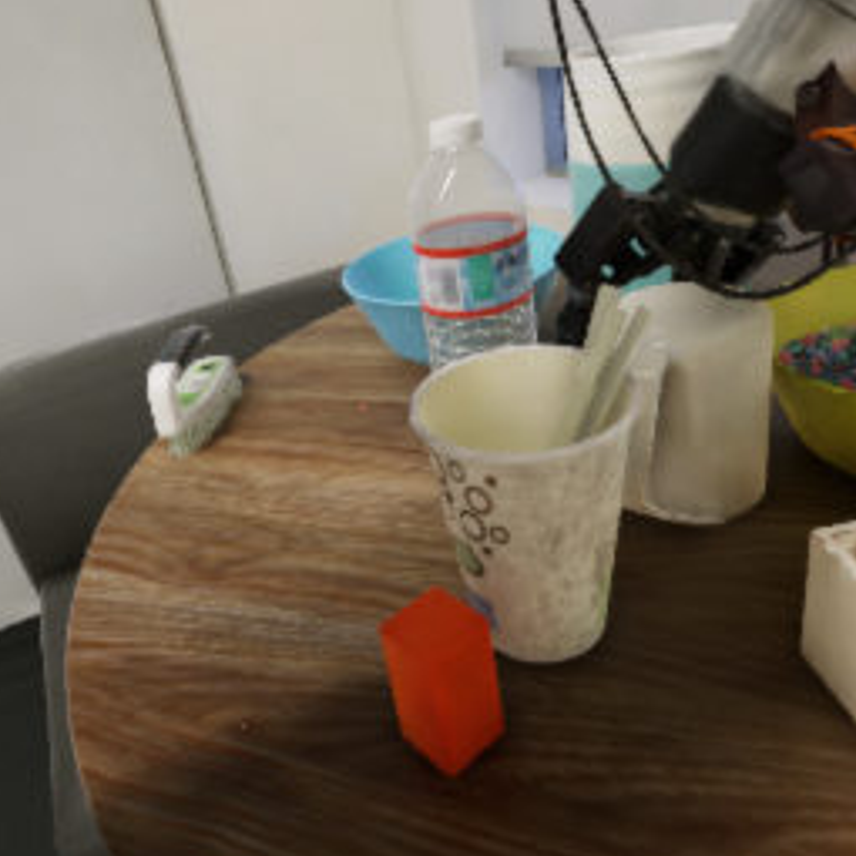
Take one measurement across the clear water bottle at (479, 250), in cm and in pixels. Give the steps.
True span: about 6.2 cm
Endpoints: (413, 261), (529, 243)
Span in pixels = sqrt((529 - 413)^2 + (261 - 243)^2) = 117 px
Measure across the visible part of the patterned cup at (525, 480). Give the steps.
True span: about 13.4 cm
Endpoints: (525, 345), (525, 660)
Span in pixels = 660 - 345 = 315 px
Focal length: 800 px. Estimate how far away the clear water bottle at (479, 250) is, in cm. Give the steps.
Distance = focal length * true span / span in pixels = 800 * 6.2 / 117 = 42.4 cm
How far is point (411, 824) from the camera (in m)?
0.29
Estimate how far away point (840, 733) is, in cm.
28.7
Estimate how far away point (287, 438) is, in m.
0.56
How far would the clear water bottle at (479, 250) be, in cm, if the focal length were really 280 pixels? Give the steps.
Distance = focal length * true span / span in pixels = 280 * 6.2 / 117 = 14.8 cm
